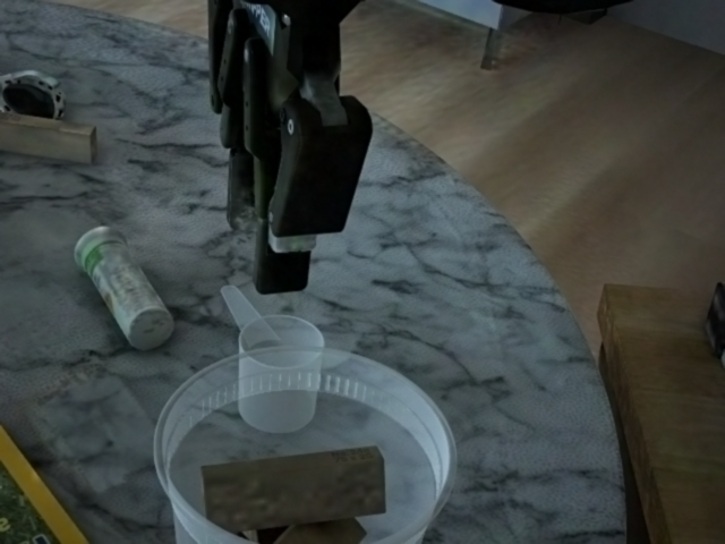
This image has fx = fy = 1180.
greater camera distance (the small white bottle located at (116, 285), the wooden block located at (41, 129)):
wooden block
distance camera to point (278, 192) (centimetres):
42
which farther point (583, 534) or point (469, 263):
point (469, 263)
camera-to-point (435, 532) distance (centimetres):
60
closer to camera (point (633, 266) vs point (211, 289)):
point (211, 289)
